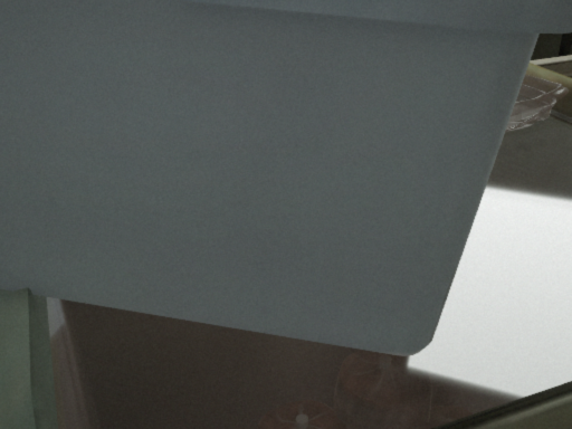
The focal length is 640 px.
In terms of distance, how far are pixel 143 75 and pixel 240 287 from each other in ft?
0.388

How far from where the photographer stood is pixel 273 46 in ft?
0.876

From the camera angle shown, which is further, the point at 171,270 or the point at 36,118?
the point at 171,270

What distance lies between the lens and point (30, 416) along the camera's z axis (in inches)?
11.29

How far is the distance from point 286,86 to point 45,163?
13.1cm

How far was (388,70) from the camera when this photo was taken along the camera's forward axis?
0.262m

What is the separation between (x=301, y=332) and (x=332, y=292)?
0.109 ft

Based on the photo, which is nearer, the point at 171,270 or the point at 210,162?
the point at 210,162

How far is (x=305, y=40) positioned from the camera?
0.863ft

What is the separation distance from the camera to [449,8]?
0.758 feet

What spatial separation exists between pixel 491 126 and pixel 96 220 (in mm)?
198

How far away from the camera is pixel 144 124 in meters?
0.297

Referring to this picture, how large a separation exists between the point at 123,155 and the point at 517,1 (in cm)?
18.6

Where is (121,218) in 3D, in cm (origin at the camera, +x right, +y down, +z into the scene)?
(-8.4, 0.2, 32.7)

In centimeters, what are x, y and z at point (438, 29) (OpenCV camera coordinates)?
(6.0, -7.2, 25.0)

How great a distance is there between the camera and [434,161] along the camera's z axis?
278 millimetres

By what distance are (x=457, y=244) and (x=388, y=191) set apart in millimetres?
44

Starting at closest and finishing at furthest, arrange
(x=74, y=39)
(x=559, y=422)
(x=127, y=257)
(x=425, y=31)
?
1. (x=425, y=31)
2. (x=74, y=39)
3. (x=559, y=422)
4. (x=127, y=257)

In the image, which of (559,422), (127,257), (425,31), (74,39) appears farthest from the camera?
(127,257)

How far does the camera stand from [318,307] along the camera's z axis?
331 mm

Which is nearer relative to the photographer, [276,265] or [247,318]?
[276,265]

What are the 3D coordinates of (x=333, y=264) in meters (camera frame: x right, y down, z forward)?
(0.023, 0.024, 0.315)

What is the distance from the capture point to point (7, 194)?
1.094 feet
